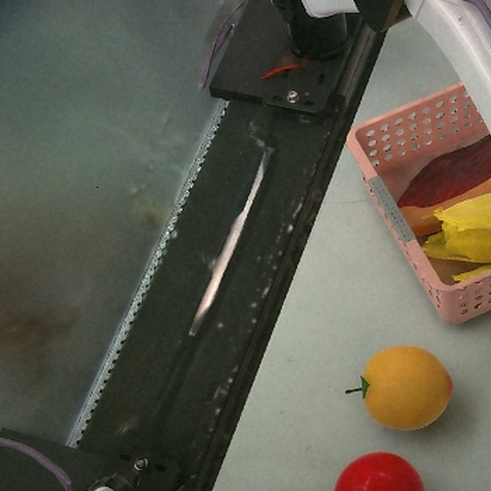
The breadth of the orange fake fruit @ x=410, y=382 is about eight centimetres.
